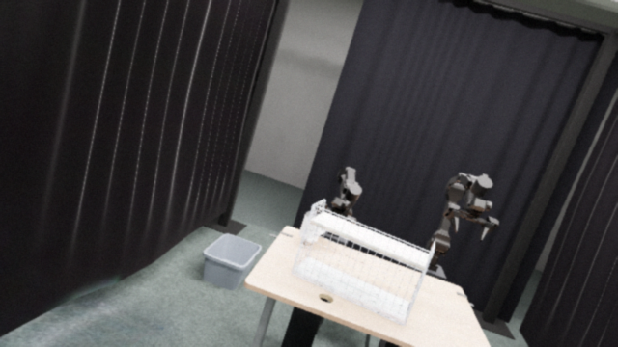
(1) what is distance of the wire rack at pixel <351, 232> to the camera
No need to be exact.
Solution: 1.3 m.
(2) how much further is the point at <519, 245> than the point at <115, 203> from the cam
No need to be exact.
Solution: About 1.1 m.
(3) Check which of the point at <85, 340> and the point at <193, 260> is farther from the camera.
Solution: The more distant is the point at <193, 260>.
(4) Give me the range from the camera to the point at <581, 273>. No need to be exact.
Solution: The camera is 2.4 m from the point at <581, 273>.
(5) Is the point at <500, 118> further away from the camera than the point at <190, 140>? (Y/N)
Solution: Y
